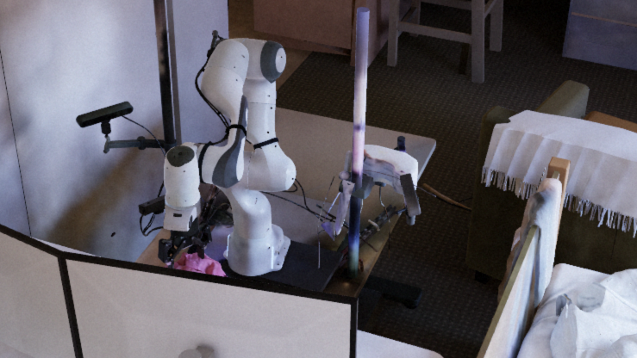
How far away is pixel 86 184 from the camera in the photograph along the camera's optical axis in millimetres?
3950

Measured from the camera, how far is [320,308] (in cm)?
211.4

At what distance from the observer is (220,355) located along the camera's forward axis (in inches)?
87.42

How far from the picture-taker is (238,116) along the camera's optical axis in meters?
2.81

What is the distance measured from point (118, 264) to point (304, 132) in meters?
1.90

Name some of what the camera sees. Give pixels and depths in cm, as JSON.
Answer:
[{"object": "towel", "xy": [546, 209], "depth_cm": 320.5}]

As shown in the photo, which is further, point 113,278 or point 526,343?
point 526,343

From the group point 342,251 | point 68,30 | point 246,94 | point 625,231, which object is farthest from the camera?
point 625,231

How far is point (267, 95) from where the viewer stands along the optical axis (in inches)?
121.13

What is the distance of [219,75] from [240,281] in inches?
33.92

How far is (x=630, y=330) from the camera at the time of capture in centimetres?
321.8

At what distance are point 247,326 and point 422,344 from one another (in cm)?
210.6

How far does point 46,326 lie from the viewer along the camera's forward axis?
235.6cm

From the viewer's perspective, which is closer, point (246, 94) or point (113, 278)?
point (113, 278)

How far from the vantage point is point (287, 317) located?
213.5 cm

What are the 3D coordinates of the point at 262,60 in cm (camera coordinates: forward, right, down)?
(296.1, -15.2, -32.1)

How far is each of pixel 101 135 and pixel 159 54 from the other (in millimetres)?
872

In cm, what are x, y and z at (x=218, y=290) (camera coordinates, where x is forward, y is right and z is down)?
(215.2, -19.7, 22.0)
